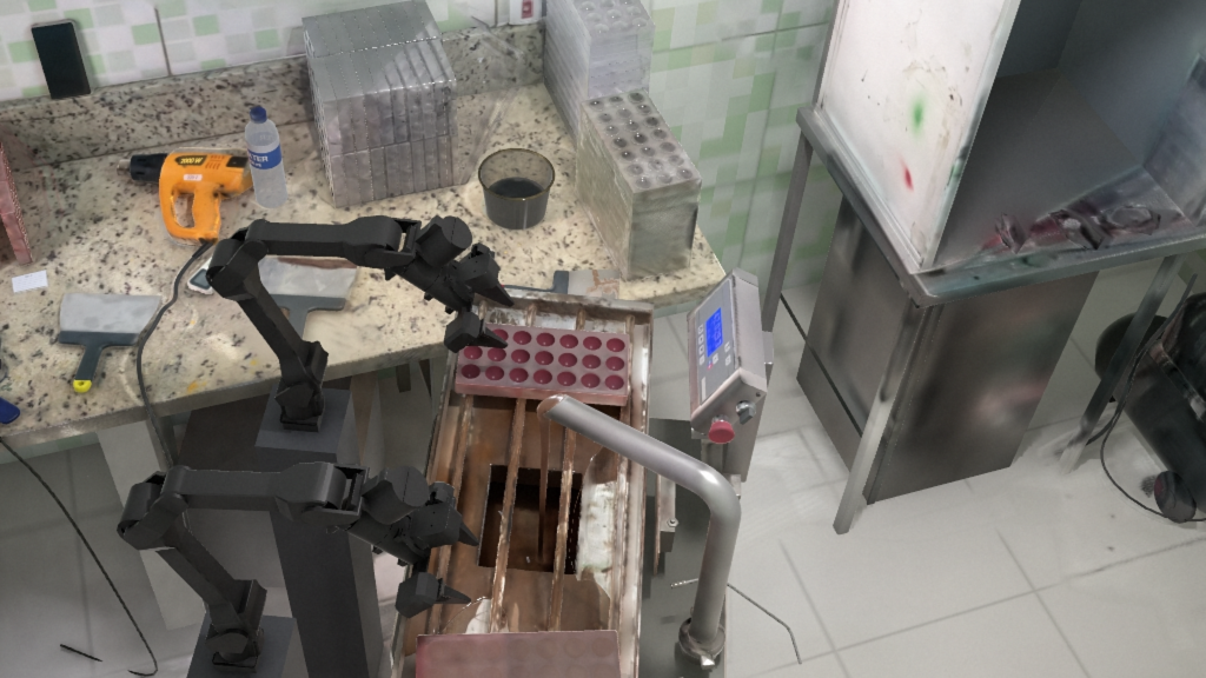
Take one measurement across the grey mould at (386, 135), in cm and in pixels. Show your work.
True span: about 30.3 cm
Edge pixels: (373, 48), (396, 197)
Apparent span = sqrt((396 - 373)^2 + (197 - 48)^2) = 151 px
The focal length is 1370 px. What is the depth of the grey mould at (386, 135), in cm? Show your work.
Distance from the camera = focal length * true span / apparent span = 1370 * 30.3 / 151 = 274.9 cm
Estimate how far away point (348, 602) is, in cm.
271.8
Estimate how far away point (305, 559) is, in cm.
260.9
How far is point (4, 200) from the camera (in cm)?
251.0
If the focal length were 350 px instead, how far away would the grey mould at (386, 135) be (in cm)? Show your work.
Distance from the camera = focal length * true span / apparent span = 350 * 30.3 / 151 = 70.2 cm
